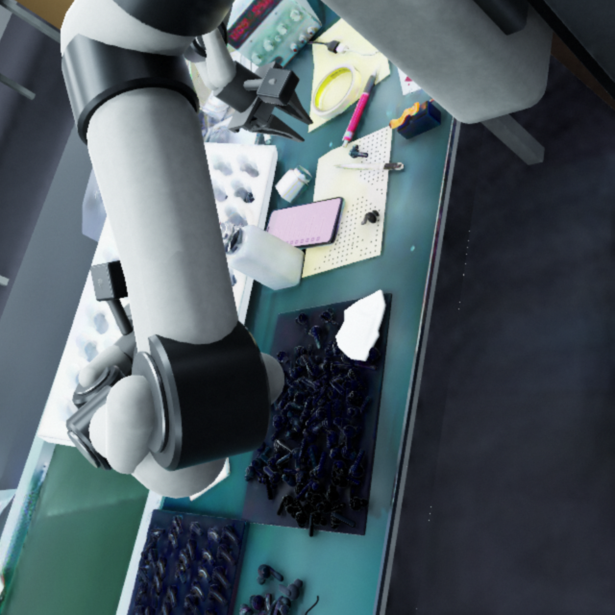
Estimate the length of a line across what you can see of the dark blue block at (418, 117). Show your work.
Actual size ≈ 6.0 cm
Edge pixels: (396, 127), (438, 109)
Size in pixels = √((438 - 396)² + (127 - 109)²) = 46 px
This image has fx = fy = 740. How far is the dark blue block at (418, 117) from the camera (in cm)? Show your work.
Depth = focal length × actual size / size in pixels = 740 × 6.0 / 46 = 96.5 cm
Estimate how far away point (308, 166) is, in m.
1.189
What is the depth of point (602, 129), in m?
1.697
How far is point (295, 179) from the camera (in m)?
1.156
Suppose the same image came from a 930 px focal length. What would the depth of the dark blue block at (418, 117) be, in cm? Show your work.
Depth = focal length × actual size / size in pixels = 930 × 6.0 / 46 = 121.3 cm
